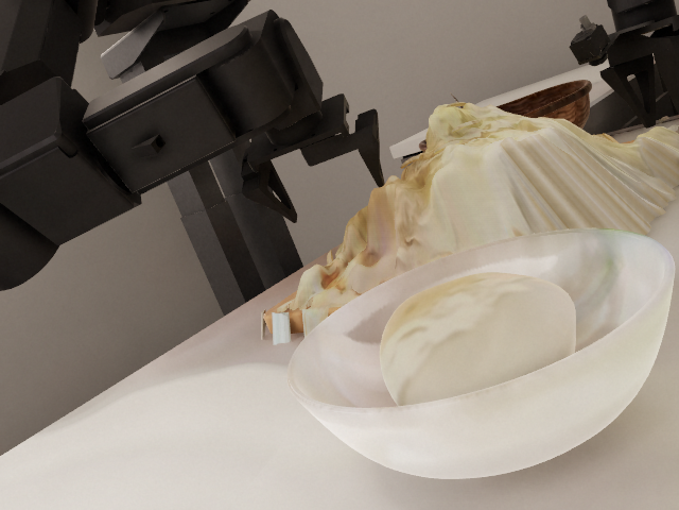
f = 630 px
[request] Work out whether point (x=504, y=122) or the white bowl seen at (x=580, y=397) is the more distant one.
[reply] Point (x=504, y=122).
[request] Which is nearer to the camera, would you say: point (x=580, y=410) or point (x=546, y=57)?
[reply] Point (x=580, y=410).
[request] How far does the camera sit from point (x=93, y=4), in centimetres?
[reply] 77cm.
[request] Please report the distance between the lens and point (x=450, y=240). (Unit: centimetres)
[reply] 47cm.
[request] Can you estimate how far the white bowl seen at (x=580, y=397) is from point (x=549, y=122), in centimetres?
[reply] 36cm.
